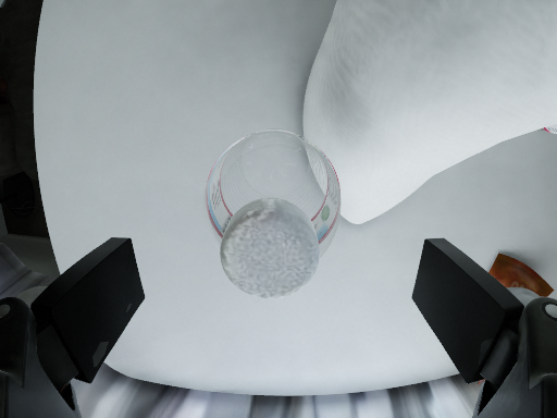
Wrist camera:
Input: Relative to the TCP, is the point at (101, 40) off to the right?
Output: No
Input: For alignment with the point at (62, 234), what lateral step should the arm take?
Output: 11.0 inches left
Input: How much should the hand move up or down, in its own frame, to line up with the point at (250, 8)?
Output: 6.2 inches up
